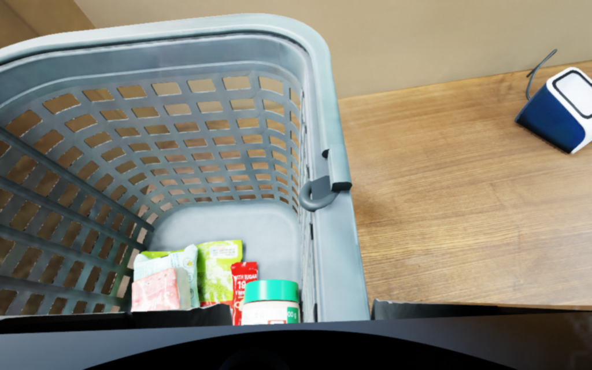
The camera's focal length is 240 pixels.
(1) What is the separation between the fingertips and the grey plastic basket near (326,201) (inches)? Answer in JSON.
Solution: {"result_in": 1.8}
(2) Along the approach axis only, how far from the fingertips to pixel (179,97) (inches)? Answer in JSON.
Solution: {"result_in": 5.6}
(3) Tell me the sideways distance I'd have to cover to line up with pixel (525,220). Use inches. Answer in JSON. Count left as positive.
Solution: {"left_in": -13.8}
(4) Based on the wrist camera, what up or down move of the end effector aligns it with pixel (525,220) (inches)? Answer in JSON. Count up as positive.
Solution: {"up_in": 0.4}
